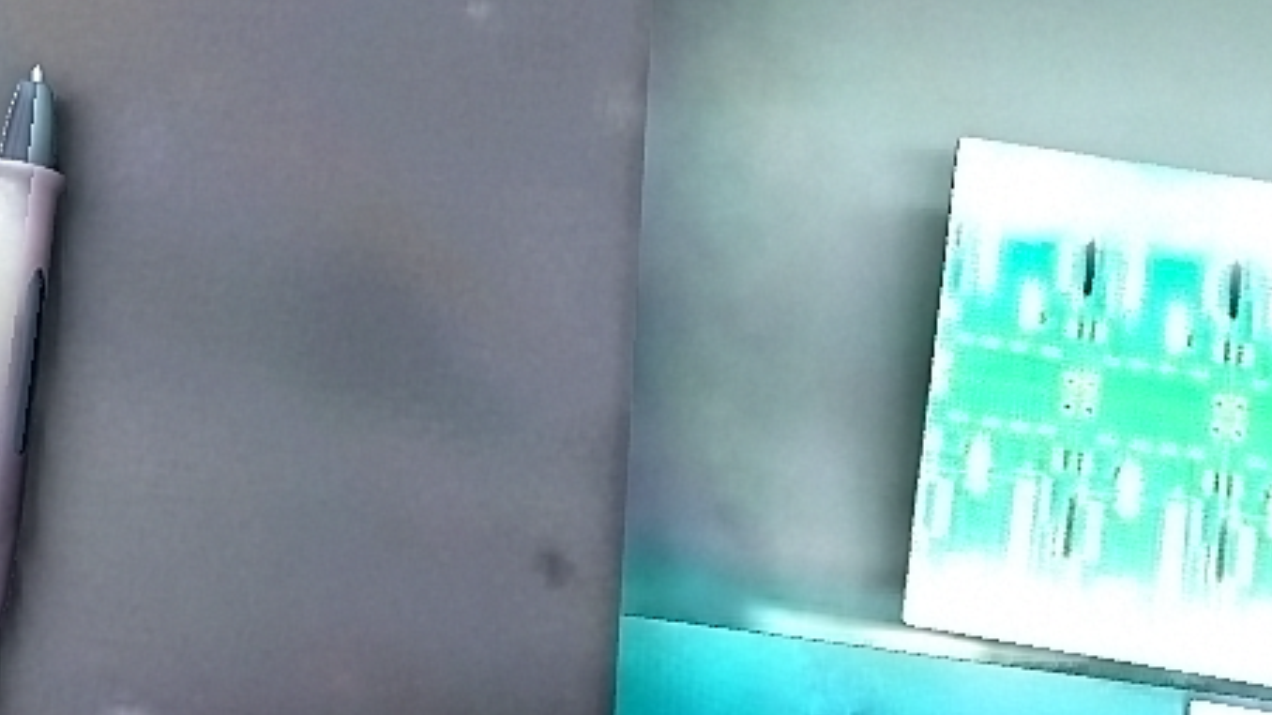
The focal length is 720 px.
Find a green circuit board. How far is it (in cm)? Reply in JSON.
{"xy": [1203, 494], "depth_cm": 21.0}
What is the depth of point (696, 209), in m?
0.25
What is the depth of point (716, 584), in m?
0.24
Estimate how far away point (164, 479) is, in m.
0.15
